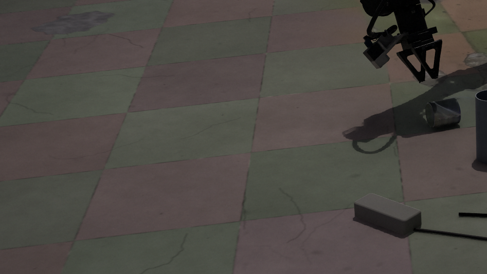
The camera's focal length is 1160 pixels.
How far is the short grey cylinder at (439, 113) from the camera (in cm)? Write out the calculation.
Actual size ≈ 7.9 cm
Opposite edges: (425, 116), (460, 109)
Size in the image = √((460 − 425)² + (116 − 109)²) = 36 px
Distance from the camera = focal length × actual size ÷ size in the image = 1160 × 7.9 ÷ 36 = 254.6 cm
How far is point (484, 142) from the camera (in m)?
2.231
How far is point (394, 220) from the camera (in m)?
2.021
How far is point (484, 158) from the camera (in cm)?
224.6
